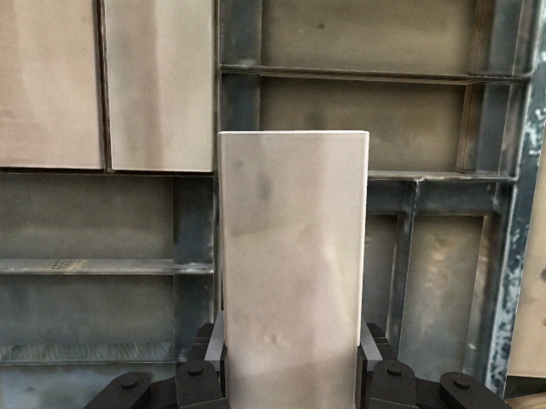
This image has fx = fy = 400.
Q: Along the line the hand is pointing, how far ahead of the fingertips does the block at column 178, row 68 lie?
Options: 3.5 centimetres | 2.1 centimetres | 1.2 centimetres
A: 3.5 centimetres
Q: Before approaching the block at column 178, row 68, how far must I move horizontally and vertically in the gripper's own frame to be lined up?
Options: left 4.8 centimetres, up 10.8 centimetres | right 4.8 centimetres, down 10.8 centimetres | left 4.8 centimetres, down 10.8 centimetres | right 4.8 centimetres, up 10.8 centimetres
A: left 4.8 centimetres, up 10.8 centimetres
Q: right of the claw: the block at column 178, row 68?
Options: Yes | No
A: No
